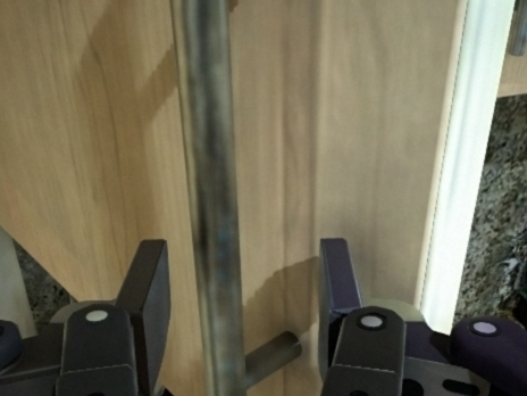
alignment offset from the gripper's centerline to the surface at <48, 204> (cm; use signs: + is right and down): [-11, 4]
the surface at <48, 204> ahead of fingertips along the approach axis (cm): 16
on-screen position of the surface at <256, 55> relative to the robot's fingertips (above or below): above
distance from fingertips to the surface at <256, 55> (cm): 6
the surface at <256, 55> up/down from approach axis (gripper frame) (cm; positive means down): -5
